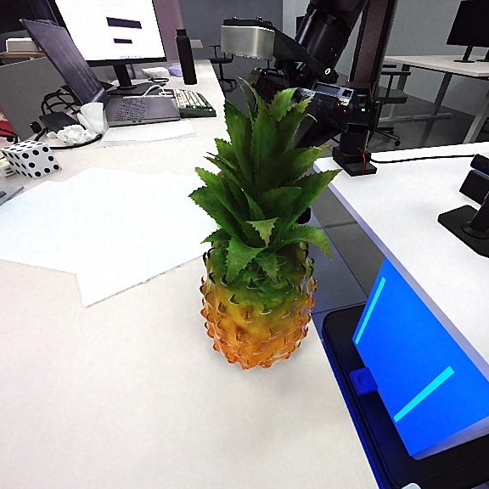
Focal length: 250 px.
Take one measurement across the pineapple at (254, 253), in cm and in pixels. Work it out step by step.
Real size ≈ 20.0 cm
Edges: (240, 365), (277, 91)
Size in pixels = √((277 − 240)² + (365 − 91)²) = 276 px
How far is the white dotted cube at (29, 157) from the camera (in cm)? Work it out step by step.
Real size ≈ 8.3 cm
Edges: (23, 141), (38, 179)
Size in pixels = √((38 − 23)² + (179 − 141)²) = 41 px
Distance from the camera = focal length × real size ÷ size in pixels = 250 × 8.3 ÷ 41 = 50.6 cm
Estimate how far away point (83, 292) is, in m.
0.299
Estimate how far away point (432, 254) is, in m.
0.358
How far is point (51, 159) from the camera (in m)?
0.533
